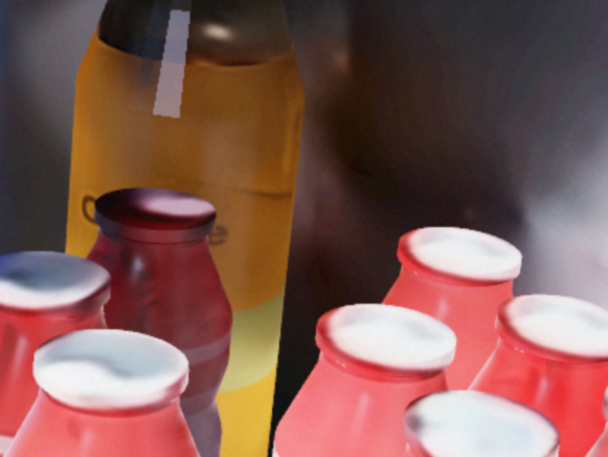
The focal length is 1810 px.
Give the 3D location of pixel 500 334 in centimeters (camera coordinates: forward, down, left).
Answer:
(37.3, 2.2, -4.1)

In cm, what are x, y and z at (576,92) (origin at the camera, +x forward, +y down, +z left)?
(40.2, -3.0, -6.0)

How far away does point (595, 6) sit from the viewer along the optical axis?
0.393m

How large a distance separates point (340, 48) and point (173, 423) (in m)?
0.170

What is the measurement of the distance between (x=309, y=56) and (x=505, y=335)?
0.472ft

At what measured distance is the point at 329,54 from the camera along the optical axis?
1.587 ft

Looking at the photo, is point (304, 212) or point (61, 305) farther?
point (304, 212)

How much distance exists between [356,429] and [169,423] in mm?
40

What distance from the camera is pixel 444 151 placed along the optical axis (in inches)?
17.66

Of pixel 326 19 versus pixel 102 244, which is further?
pixel 326 19

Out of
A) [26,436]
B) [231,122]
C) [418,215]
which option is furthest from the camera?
[418,215]

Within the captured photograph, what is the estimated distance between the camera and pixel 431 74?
449 millimetres

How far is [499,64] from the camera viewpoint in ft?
1.403

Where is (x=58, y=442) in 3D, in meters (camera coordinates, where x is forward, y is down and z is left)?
(0.328, 0.039, 0.045)

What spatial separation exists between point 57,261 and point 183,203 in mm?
49

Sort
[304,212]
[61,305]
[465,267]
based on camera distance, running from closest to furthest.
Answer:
[61,305] < [465,267] < [304,212]

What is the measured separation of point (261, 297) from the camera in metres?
0.457

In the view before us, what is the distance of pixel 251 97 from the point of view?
0.434m

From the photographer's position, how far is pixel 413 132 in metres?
0.458

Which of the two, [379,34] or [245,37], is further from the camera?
[379,34]

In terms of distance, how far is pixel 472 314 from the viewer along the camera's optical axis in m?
0.402

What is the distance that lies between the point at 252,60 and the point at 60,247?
0.318 feet

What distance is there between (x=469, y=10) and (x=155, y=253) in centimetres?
9.7
